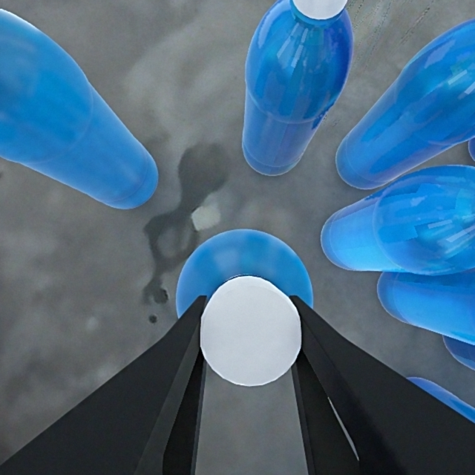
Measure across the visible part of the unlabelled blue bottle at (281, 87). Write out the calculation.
Real size ≈ 6.9 cm
Opposite edges: (246, 84), (340, 94)
Size in the image = sqrt((340 - 246)^2 + (94 - 84)^2) = 95 px
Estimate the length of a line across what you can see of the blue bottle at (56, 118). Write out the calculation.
Real size ≈ 7.0 cm
Opposite edges: (6, 159), (94, 88)
Size in the image = sqrt((94 - 6)^2 + (159 - 88)^2) = 113 px
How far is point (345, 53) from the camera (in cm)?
19.3
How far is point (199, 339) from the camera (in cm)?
8.8
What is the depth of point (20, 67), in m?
0.149
